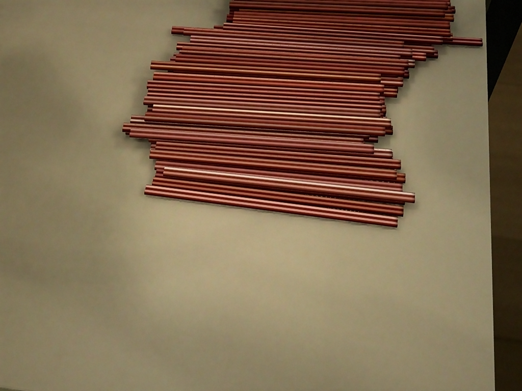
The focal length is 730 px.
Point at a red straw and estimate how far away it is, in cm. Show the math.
Location: (249, 63)
Opposite edges: (175, 58), (404, 71)
Size in the image = √((404 - 175)² + (71 - 58)²) = 229 px
Physical size ≈ 13.0 cm
Depth = focal length × physical size / size in the image = 730 × 13.0 / 229 = 41.4 cm
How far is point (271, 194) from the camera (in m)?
0.373
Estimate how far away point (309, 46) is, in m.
0.423
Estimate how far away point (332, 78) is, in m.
0.407
